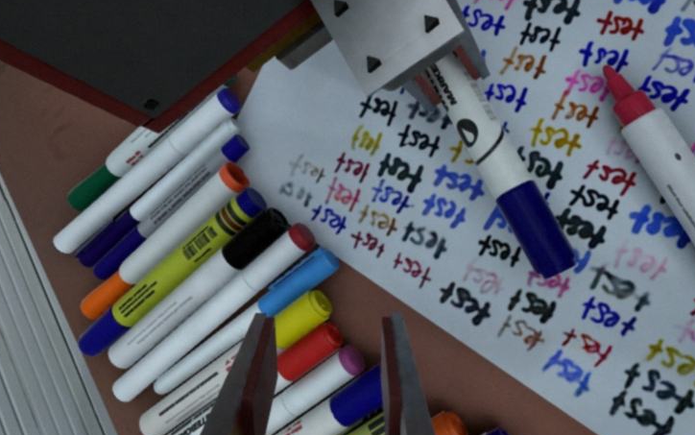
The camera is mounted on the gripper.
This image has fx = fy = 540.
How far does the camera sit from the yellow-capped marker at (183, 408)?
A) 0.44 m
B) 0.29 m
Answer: B) 0.29 m
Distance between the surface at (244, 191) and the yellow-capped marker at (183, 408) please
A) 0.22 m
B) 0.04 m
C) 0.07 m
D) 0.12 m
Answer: D) 0.12 m
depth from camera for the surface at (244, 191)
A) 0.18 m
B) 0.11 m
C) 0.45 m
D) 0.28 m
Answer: D) 0.28 m
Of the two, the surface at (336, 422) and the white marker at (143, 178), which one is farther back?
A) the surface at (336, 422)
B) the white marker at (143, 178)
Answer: B) the white marker at (143, 178)
